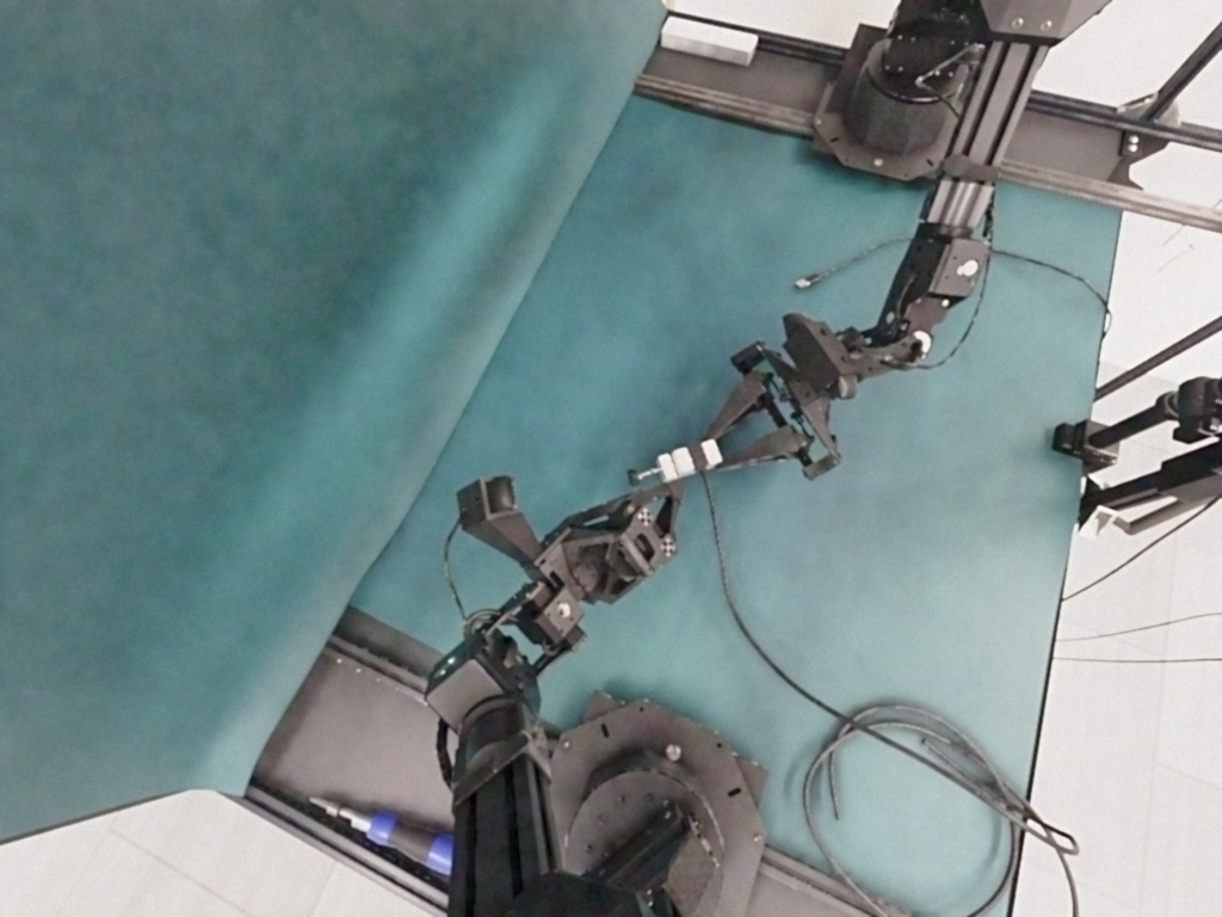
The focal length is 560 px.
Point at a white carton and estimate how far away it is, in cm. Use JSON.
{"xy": [679, 39], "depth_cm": 87.6}
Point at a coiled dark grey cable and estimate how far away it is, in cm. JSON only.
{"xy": [999, 781], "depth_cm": 51.9}
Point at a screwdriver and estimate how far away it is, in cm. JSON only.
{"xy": [437, 856], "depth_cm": 51.2}
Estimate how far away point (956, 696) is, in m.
0.56
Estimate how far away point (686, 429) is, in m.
0.67
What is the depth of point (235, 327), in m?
0.40
